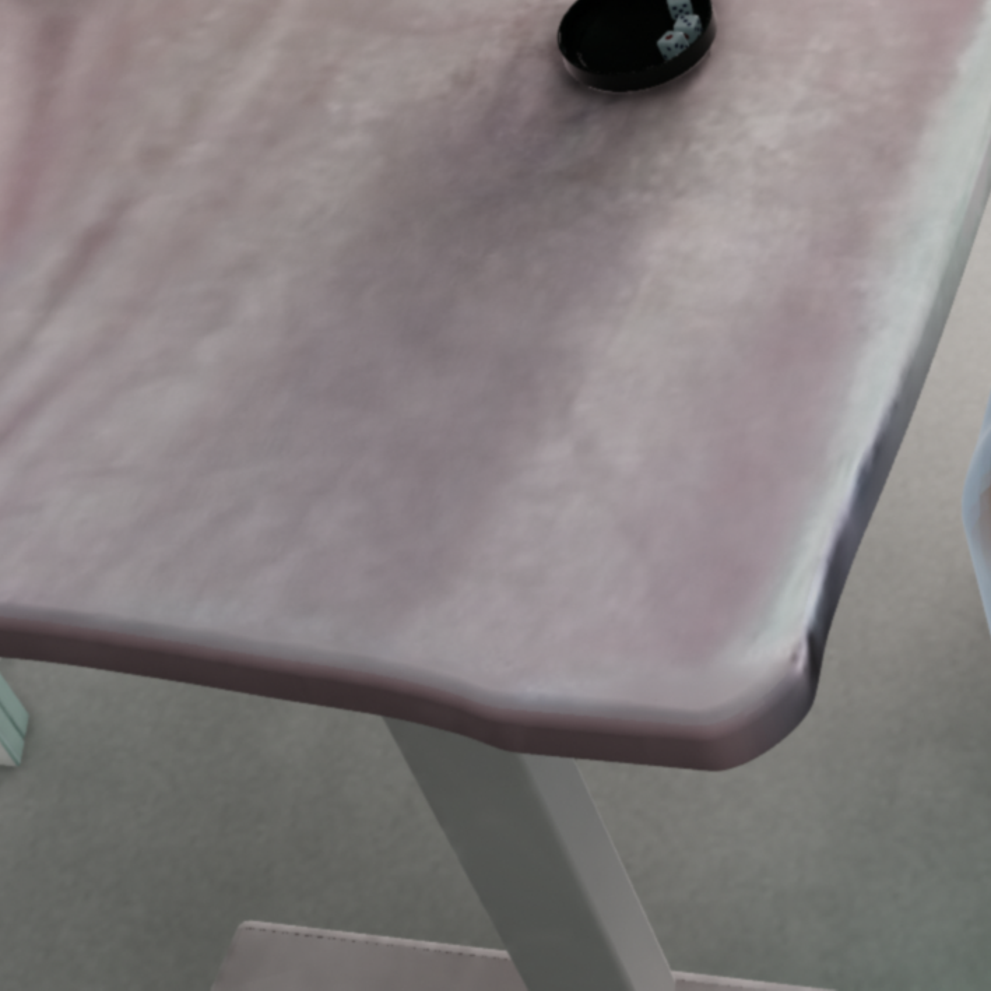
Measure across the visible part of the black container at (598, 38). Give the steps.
Physical span ≈ 8.3 cm
Opposite edges: (561, 57), (712, 7)
Span in the image = sqrt((712 - 561)^2 + (57 - 7)^2) = 159 px
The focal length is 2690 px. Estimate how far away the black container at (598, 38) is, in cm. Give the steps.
Distance from the camera = focal length * physical span / span in the image = 2690 * 8.3 / 159 = 140.4 cm
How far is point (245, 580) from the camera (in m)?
1.193
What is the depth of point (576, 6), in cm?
141.1
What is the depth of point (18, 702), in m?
2.125
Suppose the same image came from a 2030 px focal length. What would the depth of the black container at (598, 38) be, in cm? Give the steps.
Distance from the camera = focal length * physical span / span in the image = 2030 * 8.3 / 159 = 106.0 cm
